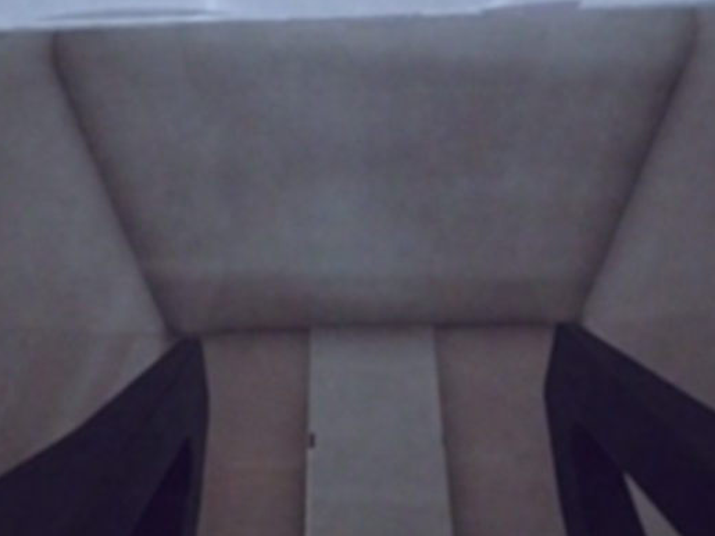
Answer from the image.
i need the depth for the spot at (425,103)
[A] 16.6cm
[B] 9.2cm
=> [A]
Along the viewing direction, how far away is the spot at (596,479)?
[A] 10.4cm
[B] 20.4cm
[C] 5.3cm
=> [A]
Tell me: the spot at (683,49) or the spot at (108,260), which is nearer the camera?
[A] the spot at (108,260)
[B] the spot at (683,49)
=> [B]
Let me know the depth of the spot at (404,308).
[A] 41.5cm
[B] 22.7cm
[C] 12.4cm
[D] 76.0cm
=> [B]
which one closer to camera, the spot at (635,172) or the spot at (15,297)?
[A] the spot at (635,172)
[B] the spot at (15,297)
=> [B]
